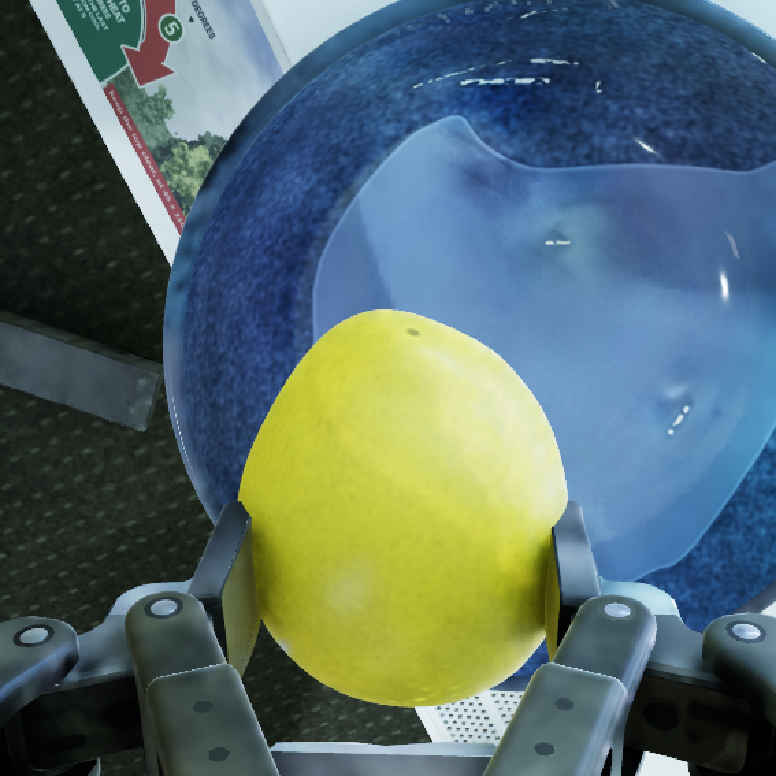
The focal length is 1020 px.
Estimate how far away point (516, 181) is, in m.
0.29
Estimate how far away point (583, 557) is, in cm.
17.5
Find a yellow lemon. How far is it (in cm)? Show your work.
Location: (390, 414)
Opposite edges: (369, 701), (431, 318)
Size in the image = √((431 − 369)² + (701 − 318)²) = 388 px
Real size ≈ 7.2 cm
Distance from the camera = focal length × real size / size in the image = 1020 × 7.2 / 388 = 18.9 cm
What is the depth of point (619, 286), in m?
0.30
